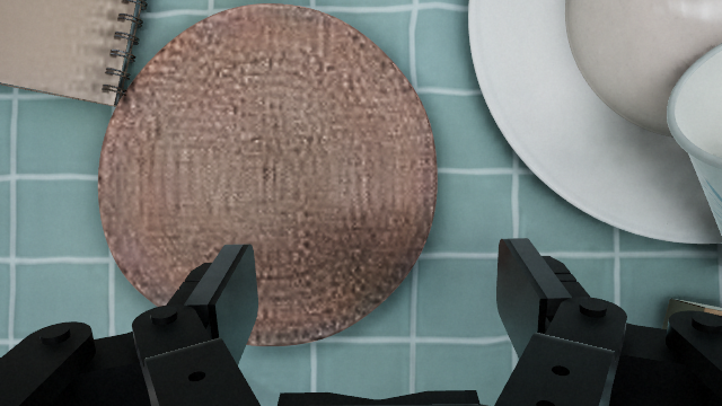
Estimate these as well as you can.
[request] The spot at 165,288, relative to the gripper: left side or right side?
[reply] left
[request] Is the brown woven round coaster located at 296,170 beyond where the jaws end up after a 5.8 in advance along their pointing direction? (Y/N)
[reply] N
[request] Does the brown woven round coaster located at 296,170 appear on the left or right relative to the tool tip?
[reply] left
